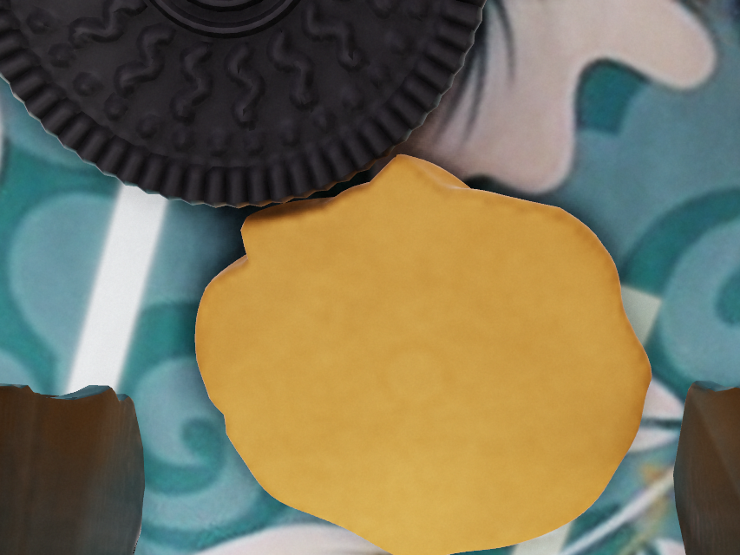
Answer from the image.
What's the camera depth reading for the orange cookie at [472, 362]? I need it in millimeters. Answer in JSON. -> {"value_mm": 98}
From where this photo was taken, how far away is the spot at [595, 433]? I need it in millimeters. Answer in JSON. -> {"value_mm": 98}
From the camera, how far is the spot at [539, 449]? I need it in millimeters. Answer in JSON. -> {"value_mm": 100}
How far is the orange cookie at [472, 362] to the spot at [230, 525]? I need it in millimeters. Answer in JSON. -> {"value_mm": 36}
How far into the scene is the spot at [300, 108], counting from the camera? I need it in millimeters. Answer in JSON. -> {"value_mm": 93}
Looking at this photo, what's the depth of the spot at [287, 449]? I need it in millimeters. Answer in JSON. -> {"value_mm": 105}
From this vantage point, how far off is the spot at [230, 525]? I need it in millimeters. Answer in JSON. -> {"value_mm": 115}
